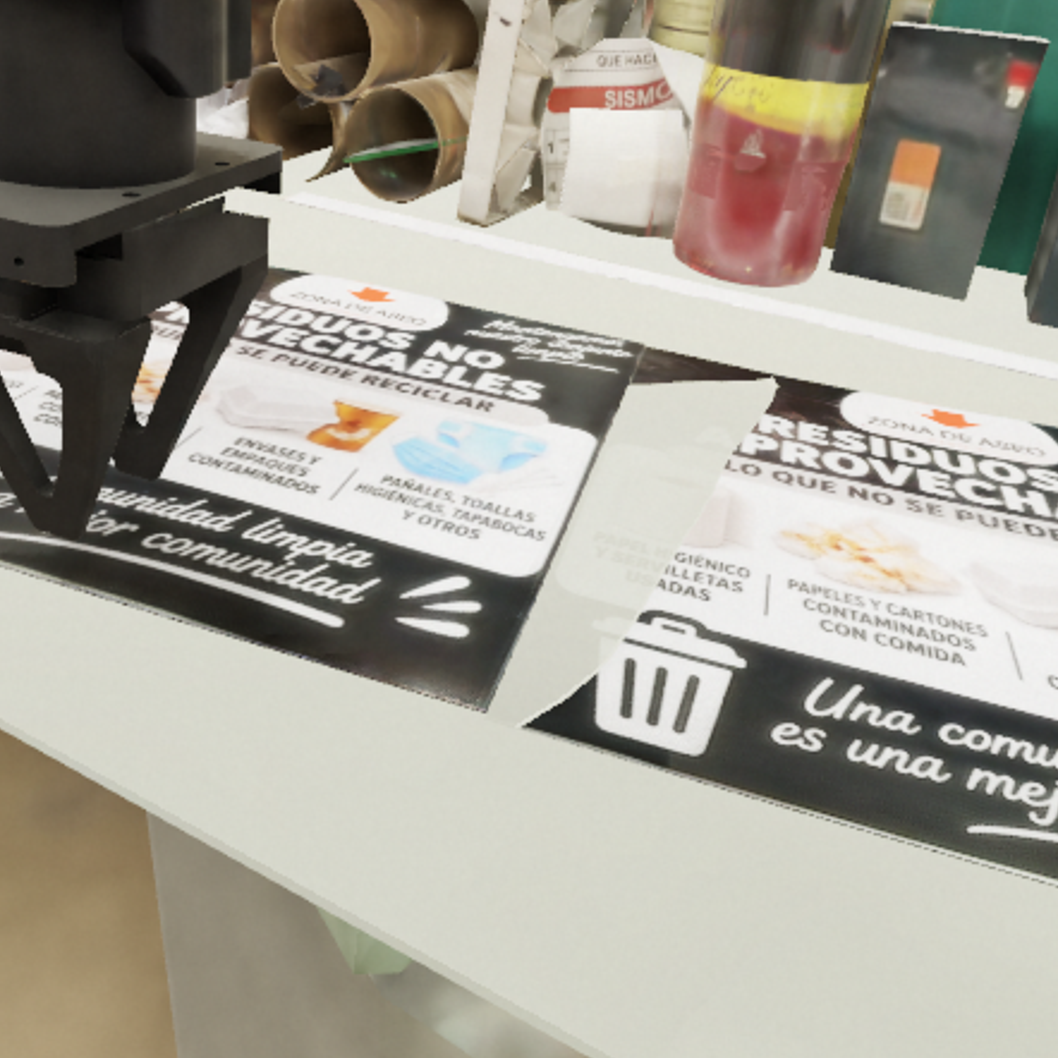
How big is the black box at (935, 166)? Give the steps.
Real span ≈ 16.4 cm
Edges: (905, 287), (970, 28)
Span in pixels = sqrt((970 - 905)^2 + (287 - 28)^2) = 267 px
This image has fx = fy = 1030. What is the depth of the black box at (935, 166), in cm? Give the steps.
Distance from the camera = focal length * real span / span in pixels = 1030 * 16.4 / 267 = 63.3 cm
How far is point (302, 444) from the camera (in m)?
0.412
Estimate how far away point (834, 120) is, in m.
0.616
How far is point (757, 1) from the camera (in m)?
0.596
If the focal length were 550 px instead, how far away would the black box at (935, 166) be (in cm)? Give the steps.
Distance from the camera = focal length * real span / span in pixels = 550 * 16.4 / 267 = 33.8 cm
